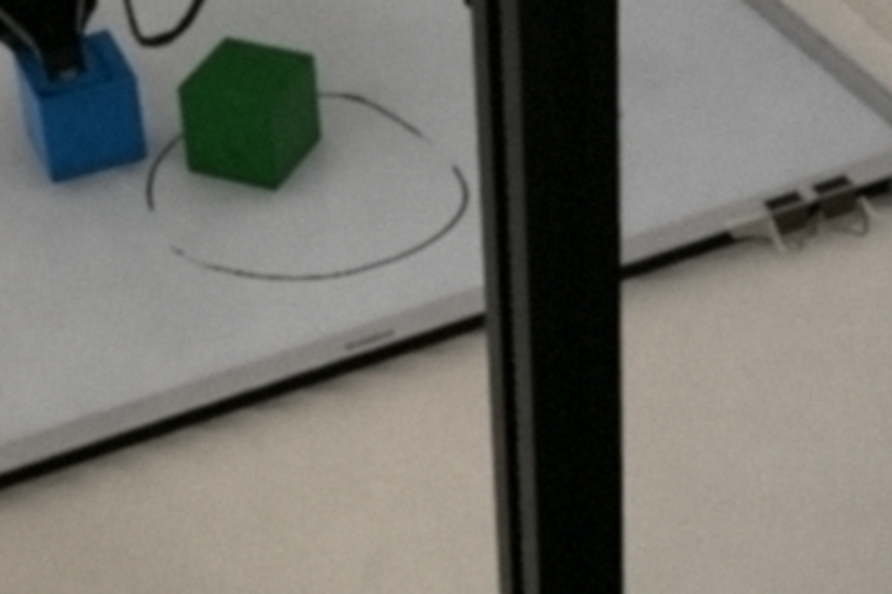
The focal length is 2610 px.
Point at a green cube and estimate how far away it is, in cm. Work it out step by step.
Position in the image: (223, 106)
Endpoints: (234, 183), (263, 44)
Size in the image = sqrt((263 - 234)**2 + (183 - 44)**2) = 142 px
True size ~ 6.7 cm
Depth = focal length * true size / size in the image = 2610 * 6.7 / 142 = 123.1 cm
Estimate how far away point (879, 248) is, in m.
1.158
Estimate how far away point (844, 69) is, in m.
1.248
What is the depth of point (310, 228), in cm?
118.4
